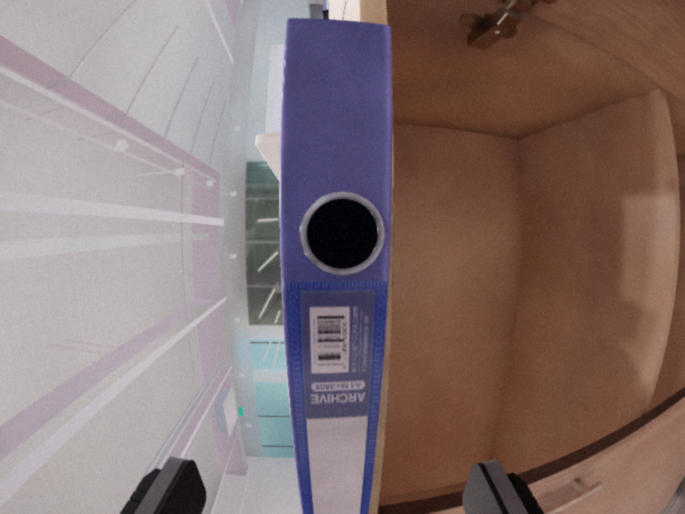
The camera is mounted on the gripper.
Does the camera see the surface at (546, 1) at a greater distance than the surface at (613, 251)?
No.
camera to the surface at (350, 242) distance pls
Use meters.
0.107
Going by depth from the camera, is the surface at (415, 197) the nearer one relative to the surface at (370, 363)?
No.
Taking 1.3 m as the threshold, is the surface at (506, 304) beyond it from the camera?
No.
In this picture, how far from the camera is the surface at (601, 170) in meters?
0.363
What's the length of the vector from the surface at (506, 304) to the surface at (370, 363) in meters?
0.600
